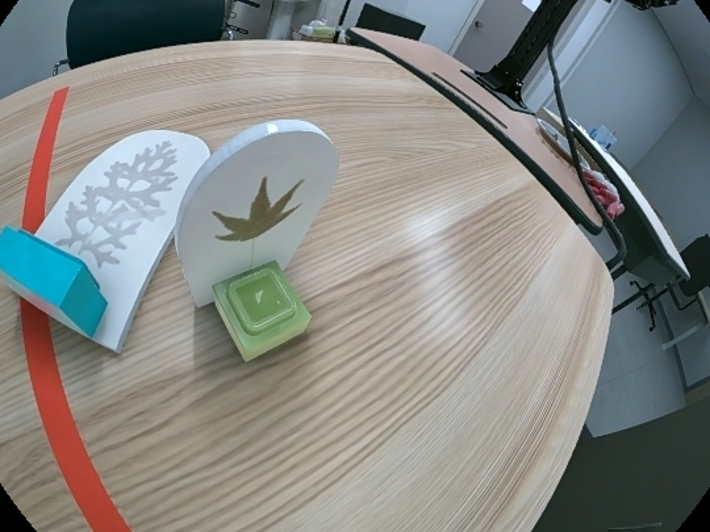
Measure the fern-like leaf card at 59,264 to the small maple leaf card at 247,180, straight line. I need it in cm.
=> 8.8 cm
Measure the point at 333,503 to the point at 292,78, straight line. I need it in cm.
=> 37.0 cm
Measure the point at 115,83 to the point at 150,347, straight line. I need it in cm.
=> 28.7 cm
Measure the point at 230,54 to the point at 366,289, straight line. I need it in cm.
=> 34.7 cm
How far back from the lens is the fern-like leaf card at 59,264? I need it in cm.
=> 7.1 cm
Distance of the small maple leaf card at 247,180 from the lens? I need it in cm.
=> 7.3 cm
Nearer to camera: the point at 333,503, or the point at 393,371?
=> The point at 333,503
